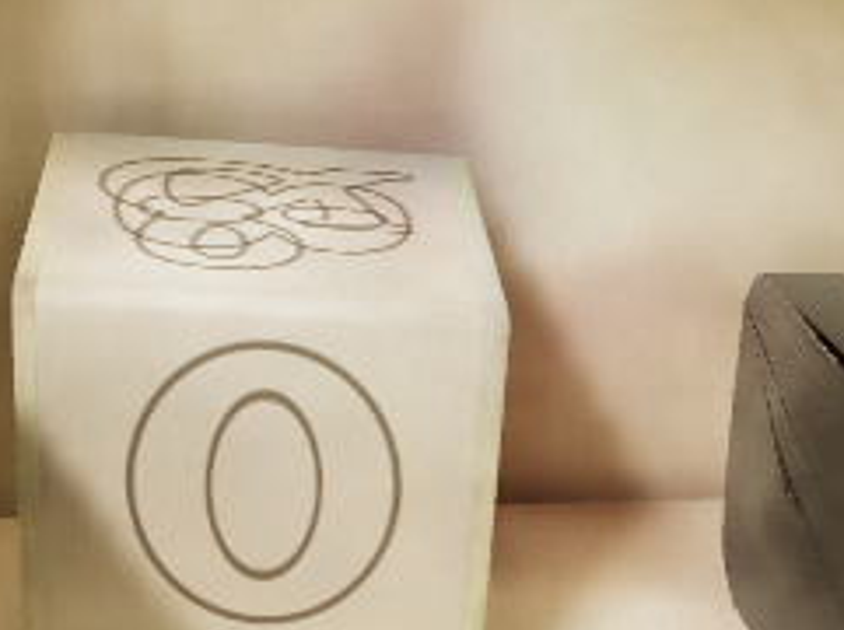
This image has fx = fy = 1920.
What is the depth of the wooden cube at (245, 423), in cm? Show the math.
Real span ≈ 3.0 cm
Edges: (14, 412), (500, 436)
Apparent span = √((500 - 14)² + (436 - 412)²) = 487 px
Distance from the camera = focal length × real span / apparent span = 1920 × 3.0 / 487 = 11.8 cm
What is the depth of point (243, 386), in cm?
11.7
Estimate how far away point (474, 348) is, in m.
0.116
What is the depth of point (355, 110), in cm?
13.9
